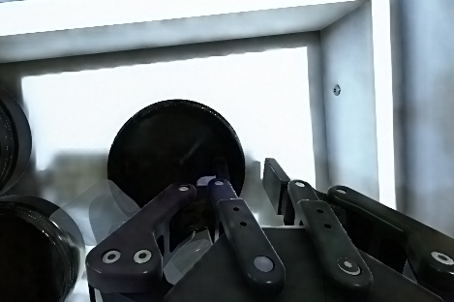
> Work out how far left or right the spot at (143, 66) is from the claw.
7.2 cm left
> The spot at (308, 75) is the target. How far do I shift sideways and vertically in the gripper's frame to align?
5.3 cm right, then 6.4 cm up
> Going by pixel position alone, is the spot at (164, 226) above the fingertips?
no
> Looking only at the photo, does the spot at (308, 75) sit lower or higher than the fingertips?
higher
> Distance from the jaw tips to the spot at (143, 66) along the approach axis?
2.9 cm
